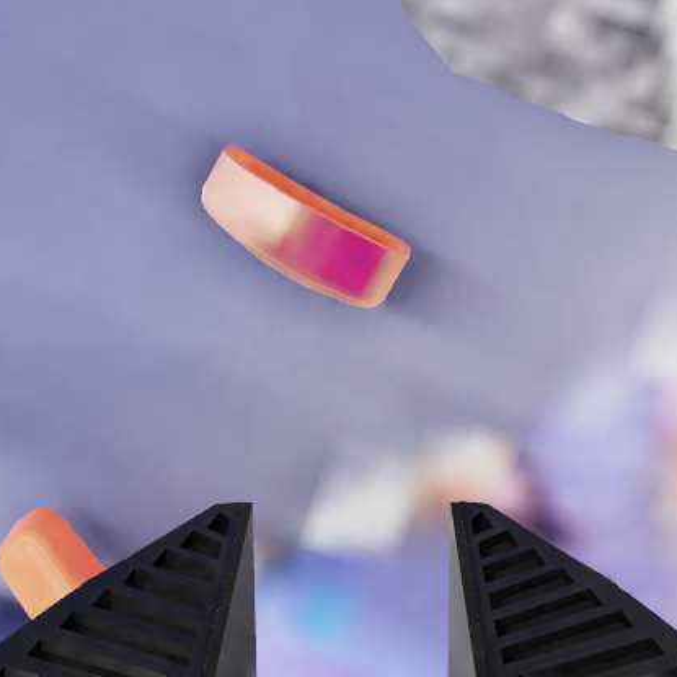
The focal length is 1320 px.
For this image, determine the depth of the spot at (640, 314). Round it. -> 9 inches or so.
Is the small curved block seen at (317, 238) within a radius of 4 inches around the gripper fingertips? Yes or no? -> Yes
What's the sideways correction so the jaws line up with the spot at (640, 314)? Round it. -> Something like 2 inches right.
